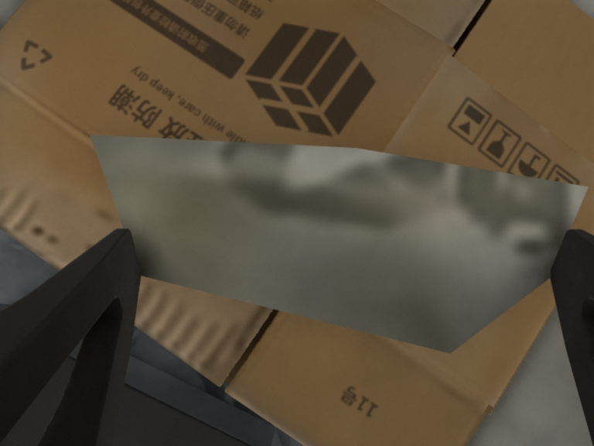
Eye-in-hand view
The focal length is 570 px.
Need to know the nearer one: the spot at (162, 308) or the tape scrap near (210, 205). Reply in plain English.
The tape scrap near (210, 205) sits closer.

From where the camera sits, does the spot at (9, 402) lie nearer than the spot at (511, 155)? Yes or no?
yes

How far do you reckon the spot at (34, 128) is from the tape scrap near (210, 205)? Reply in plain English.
That's roughly 106 mm.

